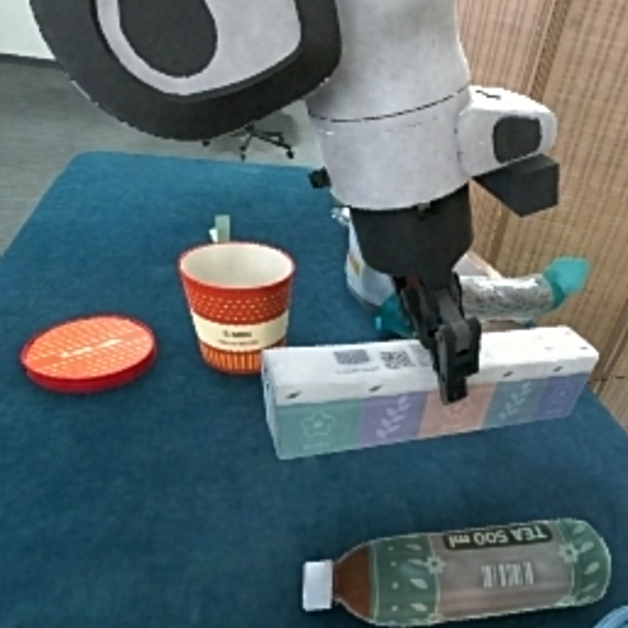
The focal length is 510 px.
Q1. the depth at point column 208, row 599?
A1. 36.8 cm

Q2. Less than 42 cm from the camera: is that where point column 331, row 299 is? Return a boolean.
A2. false

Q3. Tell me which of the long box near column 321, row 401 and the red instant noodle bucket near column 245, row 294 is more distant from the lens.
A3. the red instant noodle bucket

